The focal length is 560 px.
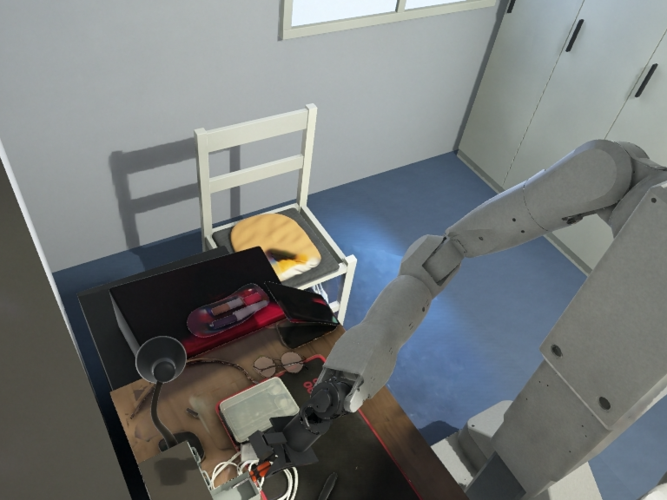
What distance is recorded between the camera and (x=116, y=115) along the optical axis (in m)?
2.155

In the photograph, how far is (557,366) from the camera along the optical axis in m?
1.052

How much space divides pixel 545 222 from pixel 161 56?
160.6 cm

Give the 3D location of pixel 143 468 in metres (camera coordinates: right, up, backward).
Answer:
(-0.362, -0.417, -1.077)

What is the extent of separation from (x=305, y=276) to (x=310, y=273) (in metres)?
0.024

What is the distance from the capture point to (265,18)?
7.214ft

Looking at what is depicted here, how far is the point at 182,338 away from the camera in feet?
4.835

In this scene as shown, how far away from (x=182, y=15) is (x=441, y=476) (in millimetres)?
1736

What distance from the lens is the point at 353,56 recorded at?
256.6cm

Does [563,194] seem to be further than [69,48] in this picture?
No

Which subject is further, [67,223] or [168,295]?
[67,223]

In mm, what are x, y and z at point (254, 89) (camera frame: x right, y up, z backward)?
(-339, 685, -2403)

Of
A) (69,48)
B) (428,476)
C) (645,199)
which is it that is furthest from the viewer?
(69,48)

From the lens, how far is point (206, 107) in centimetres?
233.8

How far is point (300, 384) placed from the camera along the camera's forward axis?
1.407 metres

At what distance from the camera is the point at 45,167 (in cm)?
215.1

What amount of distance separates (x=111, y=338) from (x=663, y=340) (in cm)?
140.9
